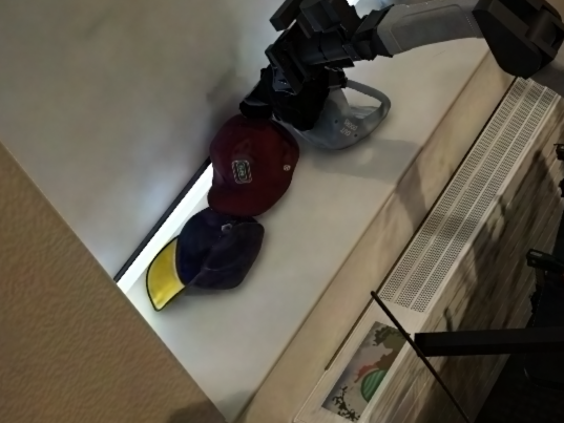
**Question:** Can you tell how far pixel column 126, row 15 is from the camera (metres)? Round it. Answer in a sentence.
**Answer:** It's 1.4 m away.

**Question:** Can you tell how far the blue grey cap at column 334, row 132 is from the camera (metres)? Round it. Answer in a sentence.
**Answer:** It's 1.5 m away.

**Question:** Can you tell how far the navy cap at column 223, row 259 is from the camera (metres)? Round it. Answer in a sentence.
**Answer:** It's 1.4 m away.

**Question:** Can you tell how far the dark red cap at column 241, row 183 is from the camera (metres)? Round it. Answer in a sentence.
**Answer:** It's 1.5 m away.

